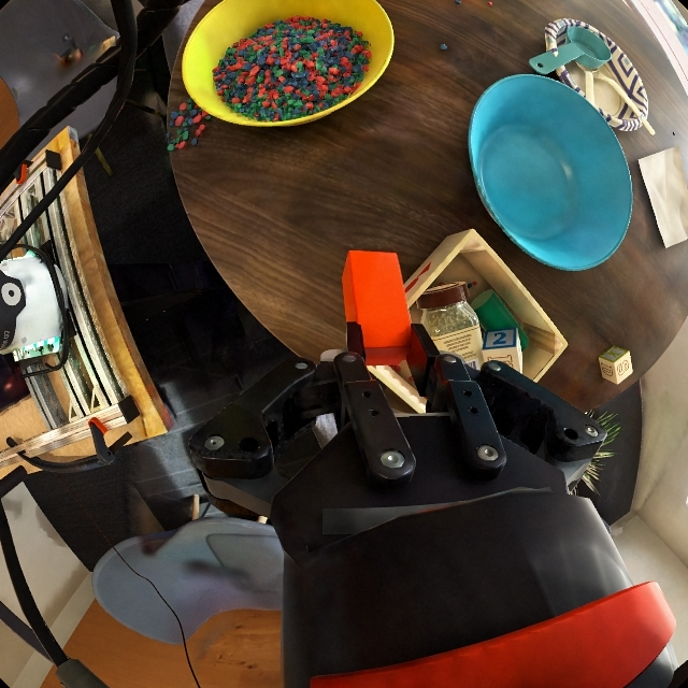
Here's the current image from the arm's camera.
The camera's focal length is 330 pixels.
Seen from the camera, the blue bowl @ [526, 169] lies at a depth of 261 mm.
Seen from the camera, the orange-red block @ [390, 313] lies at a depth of 170 mm.
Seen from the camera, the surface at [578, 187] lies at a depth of 254 mm.
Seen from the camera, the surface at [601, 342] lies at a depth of 302 mm.
